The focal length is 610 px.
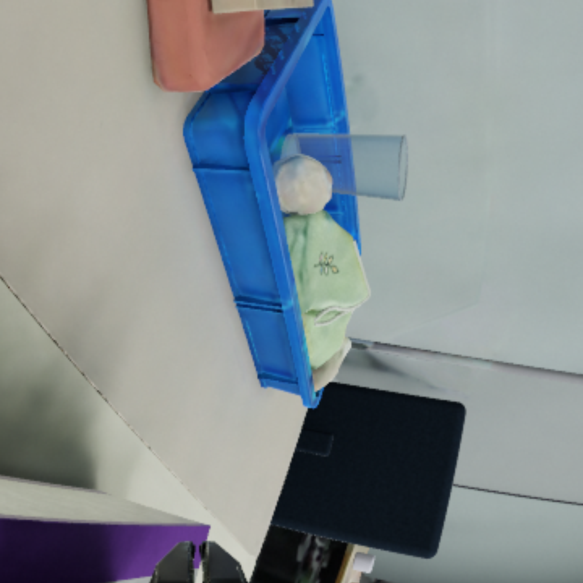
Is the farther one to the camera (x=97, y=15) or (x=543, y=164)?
(x=543, y=164)

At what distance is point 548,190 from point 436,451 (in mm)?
827

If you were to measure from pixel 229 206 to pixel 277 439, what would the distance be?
0.385 meters

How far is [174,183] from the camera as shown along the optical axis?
0.410 meters

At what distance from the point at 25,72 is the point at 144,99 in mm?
112

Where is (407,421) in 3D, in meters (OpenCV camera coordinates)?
(0.295, 0.324, 1.485)

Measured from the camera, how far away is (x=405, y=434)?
1472mm

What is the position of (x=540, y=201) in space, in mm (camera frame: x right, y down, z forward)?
(363, -127, 826)

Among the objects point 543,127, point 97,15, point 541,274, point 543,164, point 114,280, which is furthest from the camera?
point 541,274

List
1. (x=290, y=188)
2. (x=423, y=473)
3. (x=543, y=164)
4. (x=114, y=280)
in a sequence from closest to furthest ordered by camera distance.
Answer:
(x=114, y=280) → (x=290, y=188) → (x=543, y=164) → (x=423, y=473)

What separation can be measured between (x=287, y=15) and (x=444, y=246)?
55.8cm

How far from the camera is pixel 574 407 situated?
1.589 m

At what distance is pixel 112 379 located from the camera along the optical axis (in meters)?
0.364

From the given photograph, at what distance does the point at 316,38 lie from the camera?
54.9cm

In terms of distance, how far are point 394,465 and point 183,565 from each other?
139.9 centimetres

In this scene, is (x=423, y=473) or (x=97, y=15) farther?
(x=423, y=473)

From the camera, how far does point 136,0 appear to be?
0.333 metres

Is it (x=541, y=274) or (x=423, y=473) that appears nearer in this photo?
(x=541, y=274)

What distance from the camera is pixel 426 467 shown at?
1.427 m

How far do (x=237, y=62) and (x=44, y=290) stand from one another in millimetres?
206

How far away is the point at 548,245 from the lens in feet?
2.955

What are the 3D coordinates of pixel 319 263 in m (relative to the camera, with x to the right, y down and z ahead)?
(0.027, -0.027, 0.583)

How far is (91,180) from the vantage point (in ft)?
1.042
